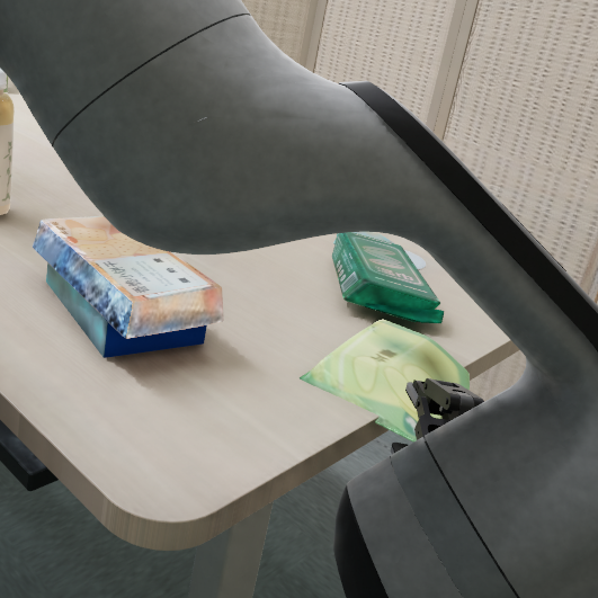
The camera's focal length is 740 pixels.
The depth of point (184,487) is 534 mm.
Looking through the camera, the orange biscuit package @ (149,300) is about 626 mm away.
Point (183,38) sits 281 mm from the camera.
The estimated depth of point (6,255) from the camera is 803 mm.
